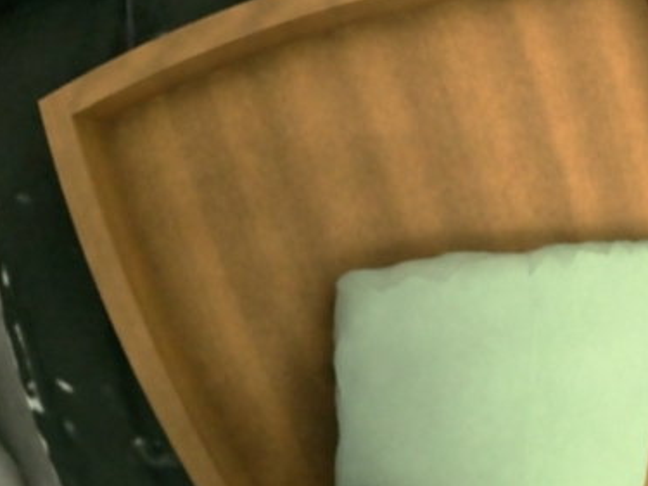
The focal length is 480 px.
Q1. Which has the larger distance to the camera, the wooden tray wall seen at column 135, row 82 or the point at column 463, row 222?
A. the wooden tray wall seen at column 135, row 82
B. the point at column 463, row 222
A1. B. the point at column 463, row 222

Q2. Distance from camera to the point at column 18, row 49: does it exceed 80 millimetres?
A. No
B. Yes
A2. B. Yes

Q3. What distance separates the point at column 638, row 317 from the camera?
A. 111 millimetres
B. 215 millimetres
C. 418 millimetres
A3. A. 111 millimetres

Q4. Is the gap between the camera and the point at column 643, row 45 smaller than 60 millimetres?
A. Yes
B. No
A4. B. No

Q5. Give me the direct distance from the wooden tray wall seen at column 135, row 82 to the point at column 18, row 49.
A. 46 millimetres
B. 31 millimetres
C. 67 millimetres
A5. C. 67 millimetres

Q6. What is the depth value of the point at column 218, row 358?
A. 513 millimetres
B. 125 millimetres
C. 1037 millimetres
D. 253 millimetres
A6. B. 125 millimetres

